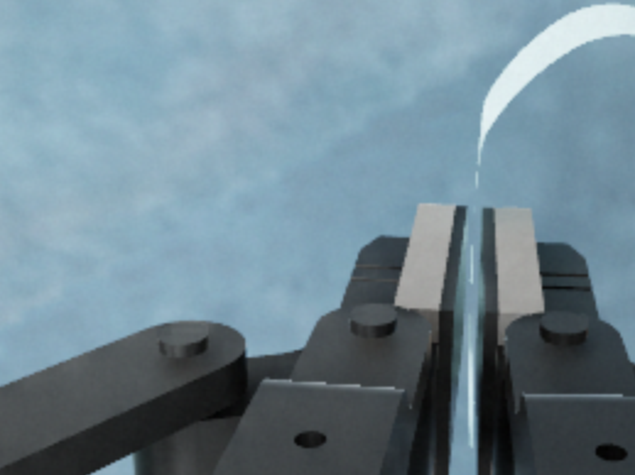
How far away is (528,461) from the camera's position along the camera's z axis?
3.56 inches

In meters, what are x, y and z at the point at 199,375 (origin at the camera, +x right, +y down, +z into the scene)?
(-0.011, 0.013, 0.110)

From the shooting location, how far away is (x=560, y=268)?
14.5 cm

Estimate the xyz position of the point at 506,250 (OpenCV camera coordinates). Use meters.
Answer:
(0.023, 0.002, 0.140)

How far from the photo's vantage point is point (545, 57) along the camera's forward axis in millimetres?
145

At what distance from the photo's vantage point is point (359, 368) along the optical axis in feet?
0.363

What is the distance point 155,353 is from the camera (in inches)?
4.51

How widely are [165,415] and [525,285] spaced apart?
4.5 centimetres

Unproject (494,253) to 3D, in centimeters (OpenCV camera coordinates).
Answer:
(2.2, 0.2, 13.9)

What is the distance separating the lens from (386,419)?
9.2 centimetres

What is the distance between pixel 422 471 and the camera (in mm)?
121

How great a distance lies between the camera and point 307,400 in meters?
0.095

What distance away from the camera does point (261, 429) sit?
0.299ft
